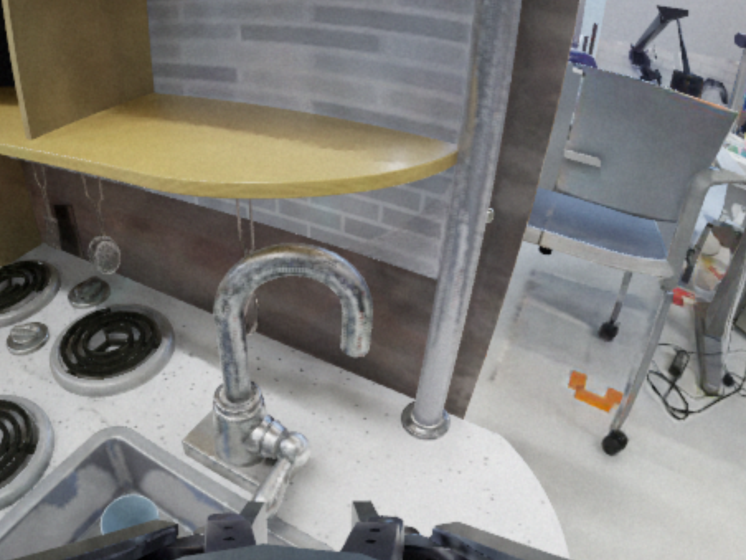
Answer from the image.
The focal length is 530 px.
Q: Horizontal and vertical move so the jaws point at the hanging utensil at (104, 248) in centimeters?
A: left by 22 cm; up by 19 cm
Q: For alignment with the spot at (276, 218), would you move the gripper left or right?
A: left
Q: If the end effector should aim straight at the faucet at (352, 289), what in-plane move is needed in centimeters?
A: right by 2 cm; up by 11 cm
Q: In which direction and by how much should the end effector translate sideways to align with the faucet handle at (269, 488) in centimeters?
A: left by 3 cm
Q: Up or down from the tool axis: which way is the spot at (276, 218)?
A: up
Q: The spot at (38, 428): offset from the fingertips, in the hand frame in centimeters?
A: left by 25 cm; up by 1 cm; forward by 23 cm
